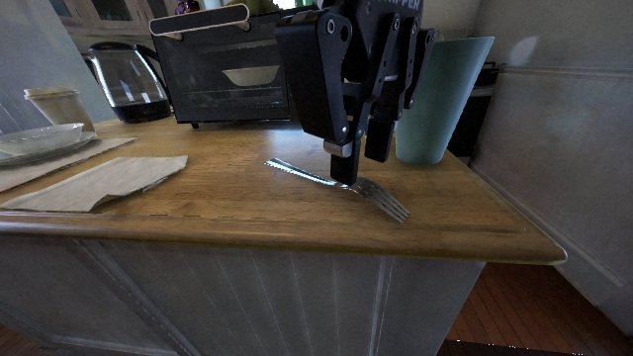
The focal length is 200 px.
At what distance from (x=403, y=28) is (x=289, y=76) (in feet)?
0.256

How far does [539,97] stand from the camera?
1.141m

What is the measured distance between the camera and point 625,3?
0.803 meters

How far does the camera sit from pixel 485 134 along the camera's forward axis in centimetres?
158.5

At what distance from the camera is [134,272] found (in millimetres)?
300

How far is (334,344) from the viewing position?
1.124ft

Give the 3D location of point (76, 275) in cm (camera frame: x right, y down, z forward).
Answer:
(-40.2, 16.3, 32.9)

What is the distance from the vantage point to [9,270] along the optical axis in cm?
35.2

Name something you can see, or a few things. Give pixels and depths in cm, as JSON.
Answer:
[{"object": "silver fork", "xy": [282, 166], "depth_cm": 26.9}, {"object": "glass electric kettle", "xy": [124, 77], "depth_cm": 56.4}, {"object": "white napkin", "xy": [74, 196], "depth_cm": 24.0}, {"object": "dish towel", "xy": [46, 166], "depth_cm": 33.5}]

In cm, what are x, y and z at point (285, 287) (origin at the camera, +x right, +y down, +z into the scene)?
(-4.3, 15.0, 26.9)

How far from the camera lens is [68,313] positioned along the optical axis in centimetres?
42.8

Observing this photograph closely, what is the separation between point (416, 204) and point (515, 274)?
4.447ft

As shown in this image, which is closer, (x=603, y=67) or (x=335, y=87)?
(x=335, y=87)

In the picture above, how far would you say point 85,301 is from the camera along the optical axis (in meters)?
0.380

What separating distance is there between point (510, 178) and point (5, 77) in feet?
9.566

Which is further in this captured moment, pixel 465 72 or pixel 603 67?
pixel 603 67

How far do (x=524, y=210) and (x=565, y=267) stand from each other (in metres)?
0.345

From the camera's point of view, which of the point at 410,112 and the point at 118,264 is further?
the point at 118,264
